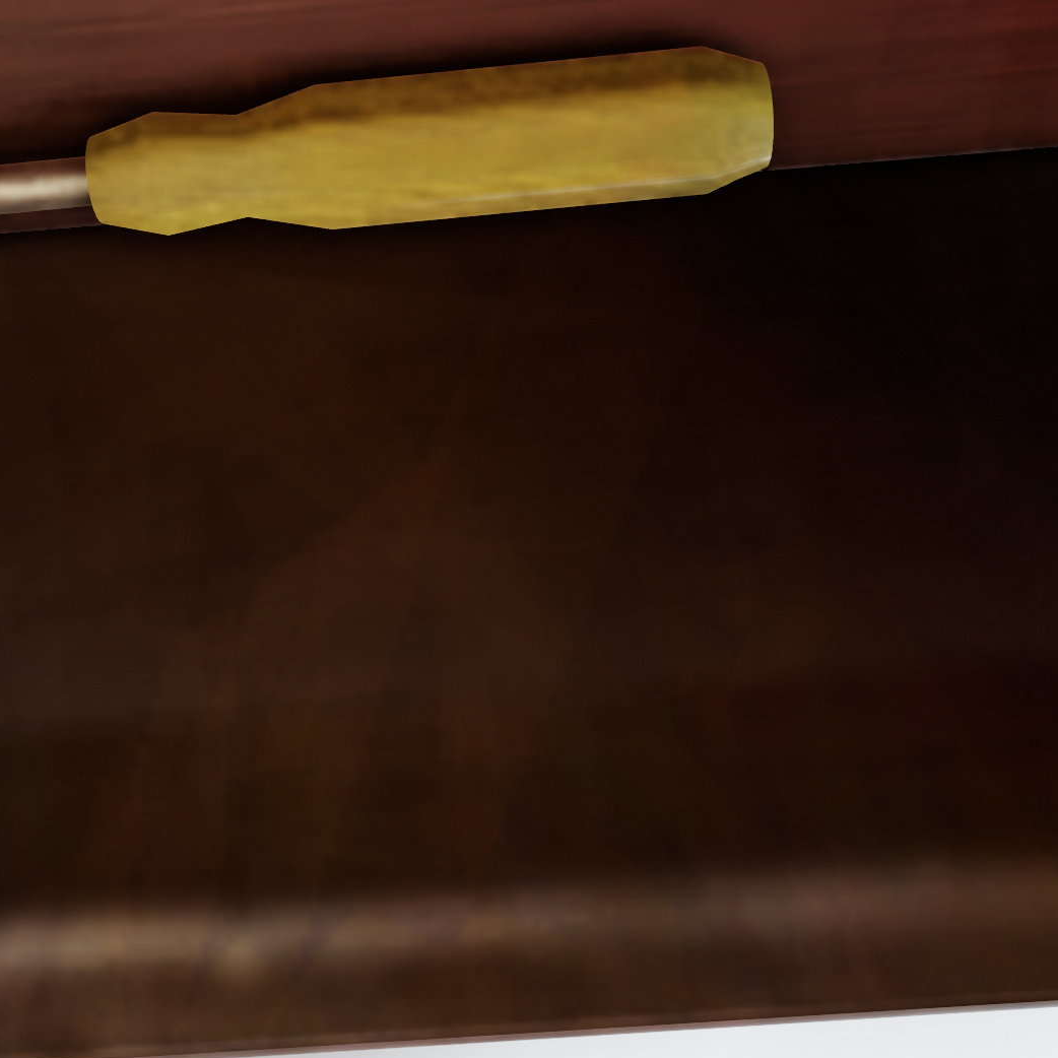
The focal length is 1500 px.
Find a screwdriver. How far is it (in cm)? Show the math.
Location: (475, 130)
Endpoints: (264, 103), (275, 221)
Span in pixels = √((275 - 264)² + (221 - 103)²) = 119 px
True span ≈ 1.4 cm
Distance = focal length × true span / span in pixels = 1500 × 1.4 / 119 = 17.6 cm
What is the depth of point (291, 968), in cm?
13.7
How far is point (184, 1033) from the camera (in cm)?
13.4
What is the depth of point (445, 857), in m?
0.14
